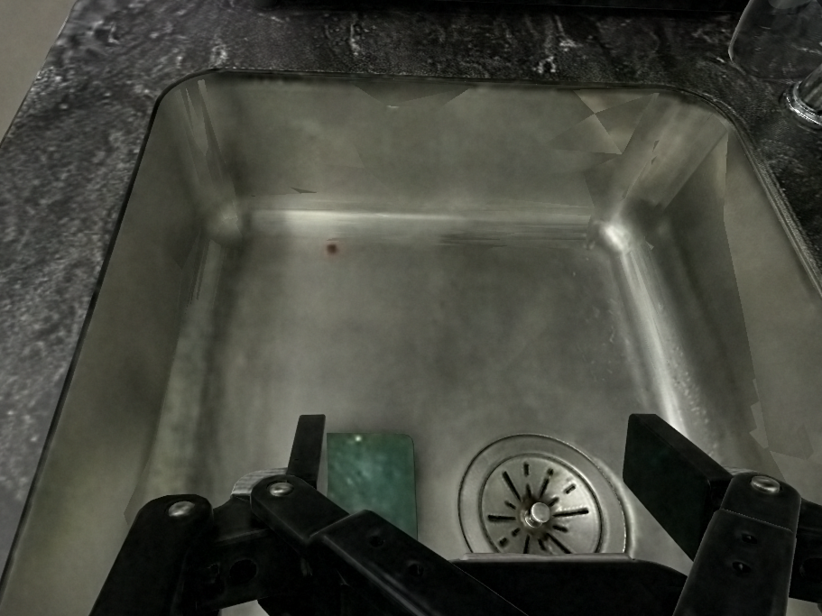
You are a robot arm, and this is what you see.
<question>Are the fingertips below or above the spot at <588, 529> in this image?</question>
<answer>Above.</answer>
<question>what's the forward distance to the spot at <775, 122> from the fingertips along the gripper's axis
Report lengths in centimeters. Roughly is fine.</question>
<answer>24 cm.</answer>
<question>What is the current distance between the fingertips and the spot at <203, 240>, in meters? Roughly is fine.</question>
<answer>0.35 m.</answer>
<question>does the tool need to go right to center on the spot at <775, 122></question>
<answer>Yep.</answer>
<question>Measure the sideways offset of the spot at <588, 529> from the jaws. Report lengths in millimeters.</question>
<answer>126 mm right.</answer>
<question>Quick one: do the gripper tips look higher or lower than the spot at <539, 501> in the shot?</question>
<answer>Higher.</answer>
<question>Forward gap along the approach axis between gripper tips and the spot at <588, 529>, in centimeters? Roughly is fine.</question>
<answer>18 cm.</answer>
